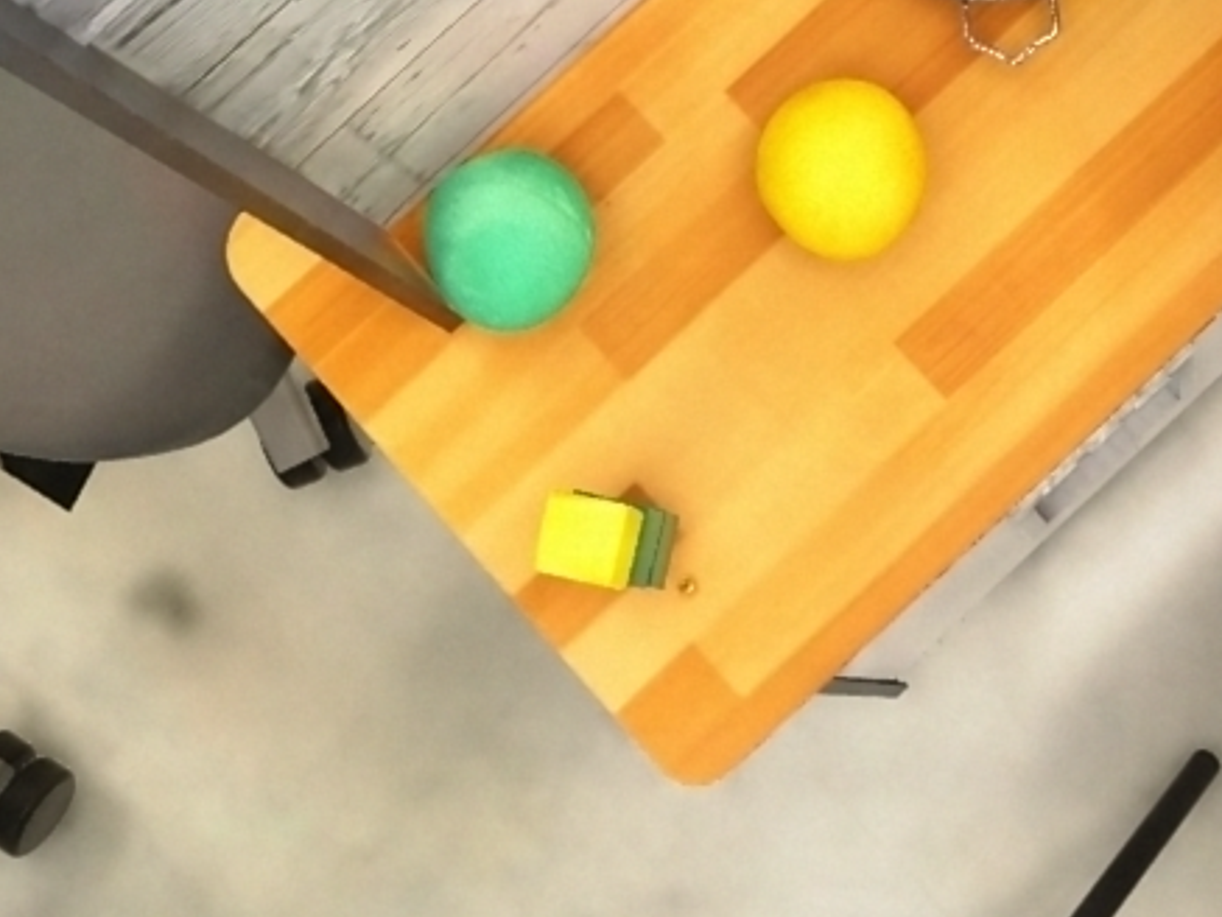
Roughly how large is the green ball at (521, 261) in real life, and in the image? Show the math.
Real span ≈ 6.7 cm
Edges: (472, 162), (550, 318)
Apparent span = √((550 − 472)² + (318 − 162)²) = 174 px
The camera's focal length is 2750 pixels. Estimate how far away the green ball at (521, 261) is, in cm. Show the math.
Distance = focal length × real span / apparent span = 2750 × 6.7 / 174 = 105.9 cm
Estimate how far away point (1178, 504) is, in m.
1.60
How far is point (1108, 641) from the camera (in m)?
1.59
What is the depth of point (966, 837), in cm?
158.2
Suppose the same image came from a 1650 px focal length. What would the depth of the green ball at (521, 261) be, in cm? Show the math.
Distance = focal length × real span / apparent span = 1650 × 6.7 / 174 = 63.5 cm
